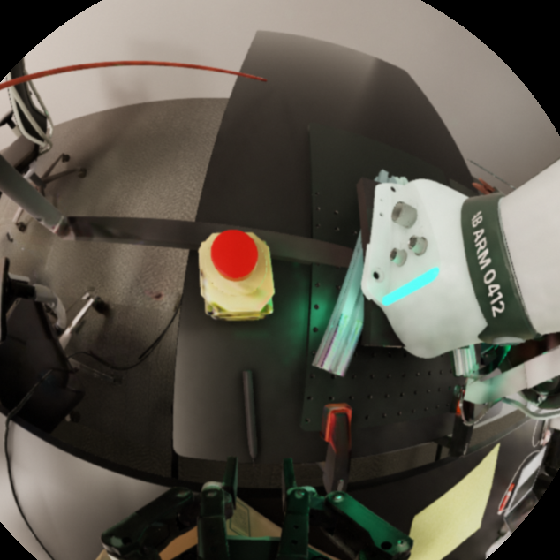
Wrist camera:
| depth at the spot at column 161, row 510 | 6.0 cm. |
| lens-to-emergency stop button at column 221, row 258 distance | 17.2 cm. |
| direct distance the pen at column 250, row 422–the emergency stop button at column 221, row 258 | 17.1 cm. |
